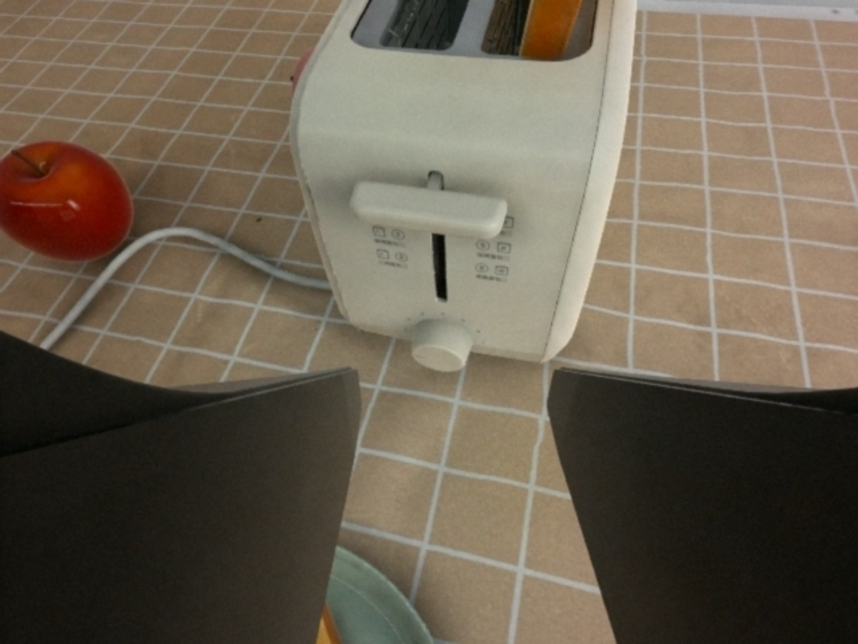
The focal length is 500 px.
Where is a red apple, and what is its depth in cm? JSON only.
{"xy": [85, 215], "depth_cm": 32.3}
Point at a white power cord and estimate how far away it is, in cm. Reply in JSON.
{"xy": [241, 255], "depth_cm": 34.1}
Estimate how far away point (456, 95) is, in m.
0.171
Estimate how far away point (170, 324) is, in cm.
33.2
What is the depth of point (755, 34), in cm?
44.8
